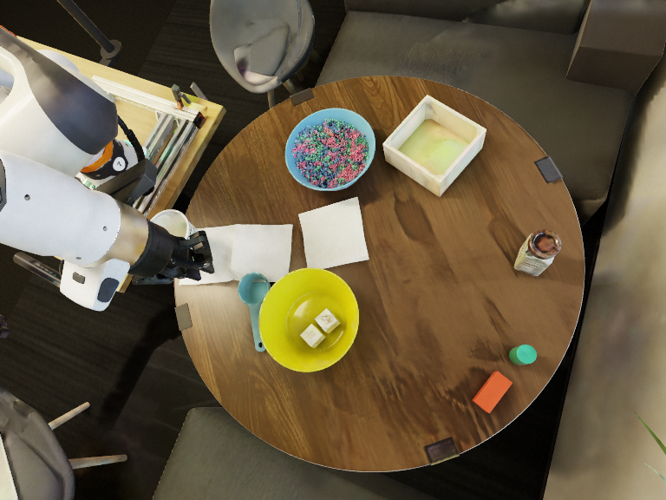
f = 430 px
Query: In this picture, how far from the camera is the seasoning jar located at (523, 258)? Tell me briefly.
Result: 673 mm from the camera.
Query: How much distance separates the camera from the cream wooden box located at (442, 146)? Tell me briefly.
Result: Roughly 827 mm from the viewpoint.
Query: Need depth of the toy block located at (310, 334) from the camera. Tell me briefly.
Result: I'd estimate 742 mm.
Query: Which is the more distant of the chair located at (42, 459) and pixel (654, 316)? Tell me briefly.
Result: The chair located at (42, 459) is farther.
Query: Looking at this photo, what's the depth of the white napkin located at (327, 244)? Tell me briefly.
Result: 819 mm from the camera.
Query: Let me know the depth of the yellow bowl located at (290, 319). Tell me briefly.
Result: About 789 mm.
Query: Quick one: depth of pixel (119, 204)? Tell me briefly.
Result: Estimated at 493 mm.
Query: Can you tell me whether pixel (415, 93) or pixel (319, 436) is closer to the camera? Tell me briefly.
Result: Pixel (319, 436) is closer to the camera.
